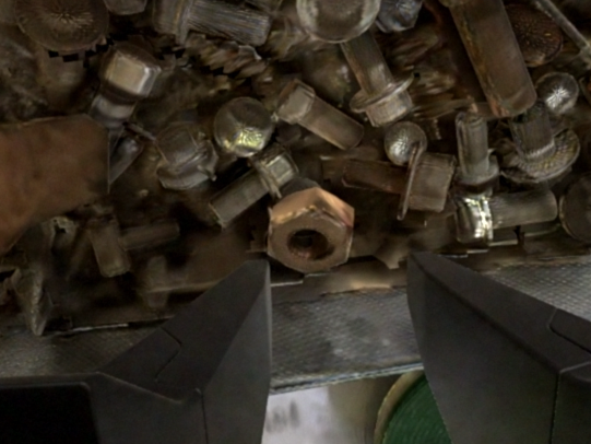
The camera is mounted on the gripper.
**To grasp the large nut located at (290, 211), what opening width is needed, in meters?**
0.019

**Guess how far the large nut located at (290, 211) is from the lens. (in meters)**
0.132

